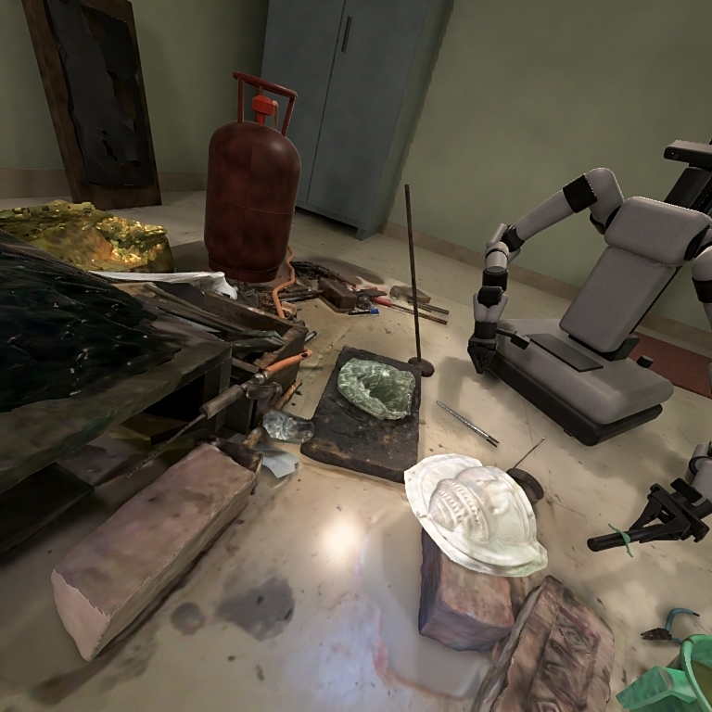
Is pixel (x=165, y=341) nearer to the point the photo was taken from than pixel (x=406, y=458)? yes
Is the brick at (x=477, y=603) nearer to the point the photo was taken from than the black tube at (x=611, y=540)? yes
Is the white mold shell at (x=474, y=511) nearer to the point the photo was taken from than pixel (x=612, y=530)? yes
Is pixel (x=604, y=179) nearer to the point the photo was taken from than pixel (x=77, y=575)? no
Is pixel (x=74, y=616) nearer to the point the photo was taken from than pixel (x=694, y=183)? yes
If I drew a straight line from the black tube at (x=611, y=540) to the brick at (x=477, y=603), how long would it be in mm? 357
